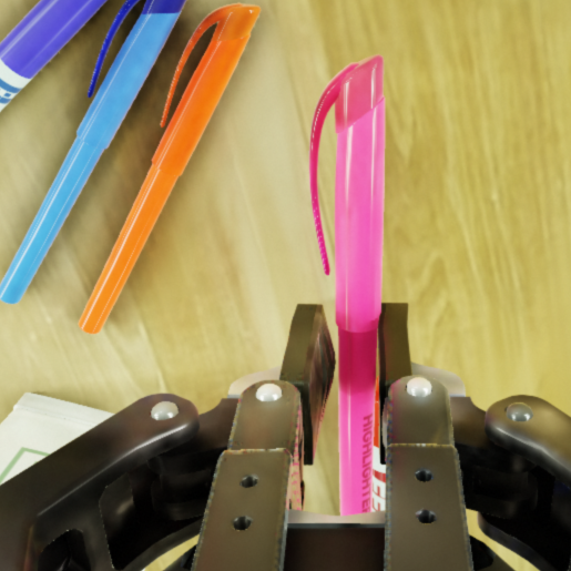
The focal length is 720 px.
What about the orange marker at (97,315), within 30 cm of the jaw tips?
Yes
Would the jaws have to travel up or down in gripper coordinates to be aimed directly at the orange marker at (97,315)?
Down
